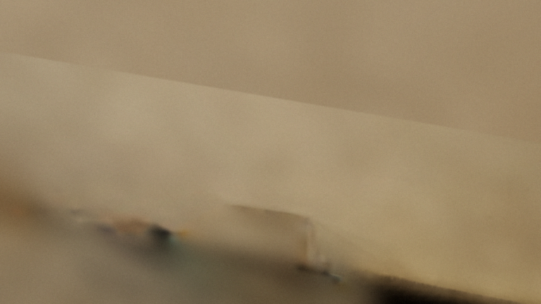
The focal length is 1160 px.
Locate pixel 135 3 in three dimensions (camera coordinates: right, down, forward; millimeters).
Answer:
(-295, -325, 2537)

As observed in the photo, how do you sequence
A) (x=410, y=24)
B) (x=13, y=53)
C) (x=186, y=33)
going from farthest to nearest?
(x=13, y=53) > (x=186, y=33) > (x=410, y=24)

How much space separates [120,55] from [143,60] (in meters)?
0.054

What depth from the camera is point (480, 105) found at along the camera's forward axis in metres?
2.479

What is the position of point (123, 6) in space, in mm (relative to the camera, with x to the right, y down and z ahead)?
(-323, -319, 2552)

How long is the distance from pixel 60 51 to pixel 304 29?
1.955ft

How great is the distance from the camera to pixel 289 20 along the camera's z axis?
246.3 centimetres

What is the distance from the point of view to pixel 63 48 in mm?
2674

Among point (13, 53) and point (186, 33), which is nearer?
point (186, 33)

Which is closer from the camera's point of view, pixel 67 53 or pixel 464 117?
pixel 464 117

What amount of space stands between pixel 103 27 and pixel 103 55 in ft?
0.260

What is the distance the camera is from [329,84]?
2.544 metres

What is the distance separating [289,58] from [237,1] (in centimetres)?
17.4

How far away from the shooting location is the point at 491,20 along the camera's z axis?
2.338 m

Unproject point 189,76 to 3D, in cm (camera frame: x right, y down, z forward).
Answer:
(-18.4, -17.1, 263.1)

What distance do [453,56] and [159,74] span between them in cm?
67.5

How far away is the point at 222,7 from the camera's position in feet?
8.156

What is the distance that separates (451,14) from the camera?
235.3 cm

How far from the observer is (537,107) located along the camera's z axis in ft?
8.019

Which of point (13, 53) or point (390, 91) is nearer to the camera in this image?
point (390, 91)

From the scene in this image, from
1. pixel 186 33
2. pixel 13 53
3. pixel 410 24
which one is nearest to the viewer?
pixel 410 24

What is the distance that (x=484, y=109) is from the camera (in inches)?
97.74

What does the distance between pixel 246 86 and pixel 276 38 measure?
157 millimetres
